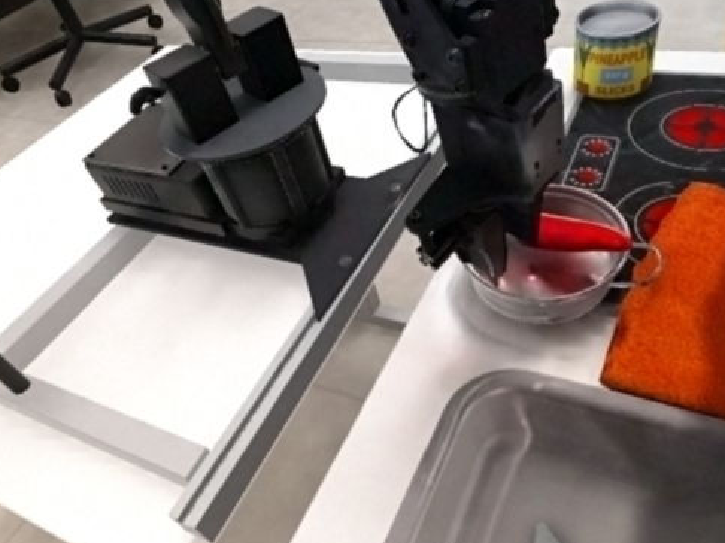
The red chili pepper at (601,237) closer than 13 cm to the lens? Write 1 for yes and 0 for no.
0
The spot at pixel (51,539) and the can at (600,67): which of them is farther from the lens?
The spot at pixel (51,539).
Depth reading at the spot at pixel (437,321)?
35.3 cm.
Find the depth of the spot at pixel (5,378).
37.6 cm.
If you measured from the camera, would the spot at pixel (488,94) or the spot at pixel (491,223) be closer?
The spot at pixel (488,94).
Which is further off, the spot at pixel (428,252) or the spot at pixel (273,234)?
The spot at pixel (273,234).
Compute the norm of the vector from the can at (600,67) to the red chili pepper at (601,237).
20.6 cm.
